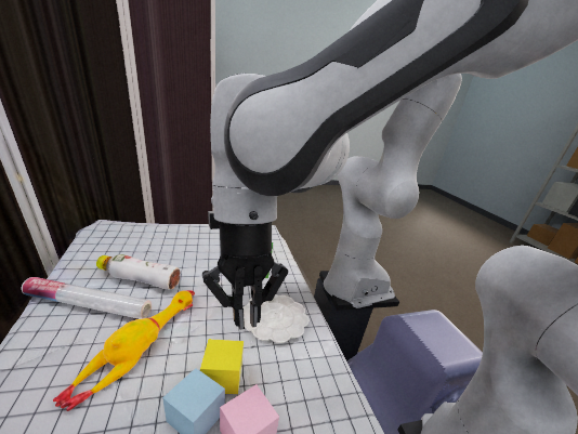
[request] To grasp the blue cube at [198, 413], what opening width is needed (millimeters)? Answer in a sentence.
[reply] The span of the blue cube at [198, 413] from edge to edge is 96 mm.
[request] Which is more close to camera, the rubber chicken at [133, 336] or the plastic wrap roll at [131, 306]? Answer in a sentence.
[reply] Looking at the rubber chicken at [133, 336] and the plastic wrap roll at [131, 306], what sits nearer the lens is the rubber chicken.
